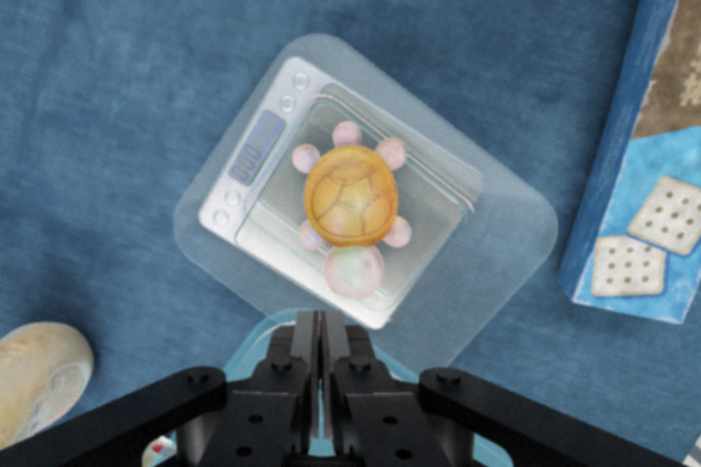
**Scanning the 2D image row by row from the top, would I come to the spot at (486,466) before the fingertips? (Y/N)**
N.

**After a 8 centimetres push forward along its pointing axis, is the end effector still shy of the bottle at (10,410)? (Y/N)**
N

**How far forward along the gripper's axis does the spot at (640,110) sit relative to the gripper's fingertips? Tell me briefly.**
Approximately 9.5 centimetres.

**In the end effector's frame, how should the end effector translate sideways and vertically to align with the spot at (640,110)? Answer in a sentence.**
The gripper should go 13.7 centimetres right and 7.3 centimetres up.

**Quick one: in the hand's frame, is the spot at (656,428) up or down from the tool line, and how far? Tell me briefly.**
Looks like 10.5 centimetres down.

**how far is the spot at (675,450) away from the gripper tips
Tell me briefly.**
approx 28.0 centimetres

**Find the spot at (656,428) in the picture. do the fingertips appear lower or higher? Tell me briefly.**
In the picture, the fingertips appear higher than the spot at (656,428).

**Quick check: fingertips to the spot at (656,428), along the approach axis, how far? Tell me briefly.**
Approximately 13.7 centimetres.

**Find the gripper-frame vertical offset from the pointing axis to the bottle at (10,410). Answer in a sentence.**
Move 6.1 centimetres down.

